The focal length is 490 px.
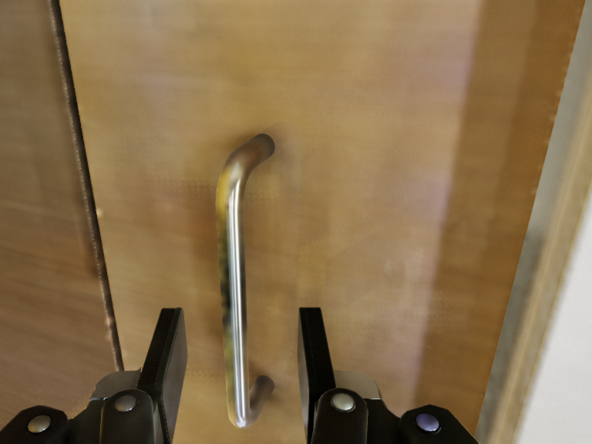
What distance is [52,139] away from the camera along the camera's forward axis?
0.614 feet

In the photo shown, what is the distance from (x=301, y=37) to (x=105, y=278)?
138 millimetres

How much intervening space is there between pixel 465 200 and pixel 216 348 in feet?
0.383

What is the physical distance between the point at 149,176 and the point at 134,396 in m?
0.086

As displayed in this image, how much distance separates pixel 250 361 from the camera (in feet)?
0.656

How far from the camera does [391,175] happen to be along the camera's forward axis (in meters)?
0.148

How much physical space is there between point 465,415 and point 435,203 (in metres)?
0.079

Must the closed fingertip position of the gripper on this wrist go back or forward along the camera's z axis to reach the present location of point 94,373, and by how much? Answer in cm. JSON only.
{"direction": "forward", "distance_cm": 7.8}

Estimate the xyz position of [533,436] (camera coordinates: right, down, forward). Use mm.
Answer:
(62, 56, 133)

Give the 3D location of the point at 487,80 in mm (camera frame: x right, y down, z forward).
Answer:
(48, -36, 129)

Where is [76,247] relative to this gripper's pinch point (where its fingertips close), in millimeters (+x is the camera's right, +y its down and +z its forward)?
(-77, -24, 44)

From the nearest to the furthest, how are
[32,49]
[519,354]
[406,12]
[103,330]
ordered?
[406,12]
[519,354]
[32,49]
[103,330]

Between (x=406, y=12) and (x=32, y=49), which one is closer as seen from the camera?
(x=406, y=12)

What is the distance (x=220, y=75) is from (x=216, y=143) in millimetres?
22

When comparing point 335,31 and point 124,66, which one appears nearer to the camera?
point 335,31

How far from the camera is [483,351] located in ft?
0.531

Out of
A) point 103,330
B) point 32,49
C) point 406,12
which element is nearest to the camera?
point 406,12

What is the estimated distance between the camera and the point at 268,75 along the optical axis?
5.80 inches

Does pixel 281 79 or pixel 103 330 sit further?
pixel 103 330

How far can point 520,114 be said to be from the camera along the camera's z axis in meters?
0.130

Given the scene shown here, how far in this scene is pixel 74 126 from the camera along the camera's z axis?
0.598 feet

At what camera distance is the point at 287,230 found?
0.168 m

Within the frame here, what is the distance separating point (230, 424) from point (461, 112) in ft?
0.542

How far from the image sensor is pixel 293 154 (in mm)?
155

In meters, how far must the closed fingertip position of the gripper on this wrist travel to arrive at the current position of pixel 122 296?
0.074

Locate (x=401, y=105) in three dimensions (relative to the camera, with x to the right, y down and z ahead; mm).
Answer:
(29, -32, 138)

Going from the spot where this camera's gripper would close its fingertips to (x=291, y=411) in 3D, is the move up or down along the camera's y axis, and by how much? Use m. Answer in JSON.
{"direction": "down", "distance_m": 0.042}
